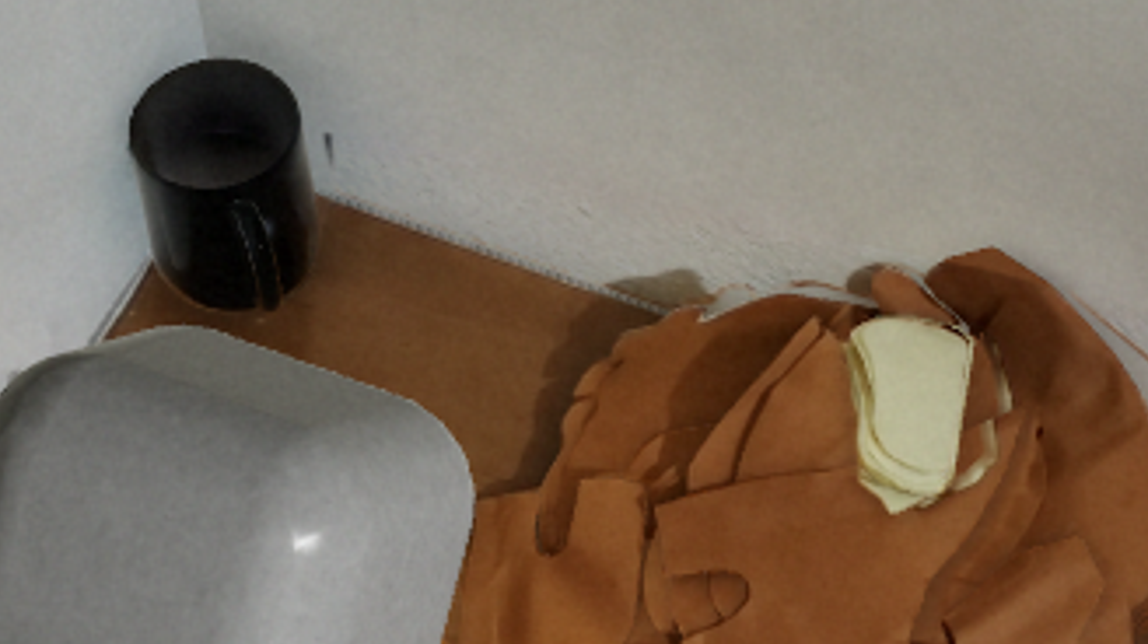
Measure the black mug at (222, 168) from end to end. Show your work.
Physical size ~ 12.7 cm
Opposite edges: (202, 60), (248, 310)
Size in pixels = sqrt((248 - 202)**2 + (310 - 60)**2) = 254 px
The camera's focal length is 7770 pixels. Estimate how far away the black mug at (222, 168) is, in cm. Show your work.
Distance from the camera = focal length * physical size / size in pixels = 7770 * 12.7 / 254 = 388.5 cm
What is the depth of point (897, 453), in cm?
368.1
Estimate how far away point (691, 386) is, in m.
3.764
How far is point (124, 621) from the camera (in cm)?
260.9
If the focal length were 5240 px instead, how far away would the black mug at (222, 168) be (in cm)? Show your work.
Distance from the camera = focal length * physical size / size in pixels = 5240 * 12.7 / 254 = 262.0 cm
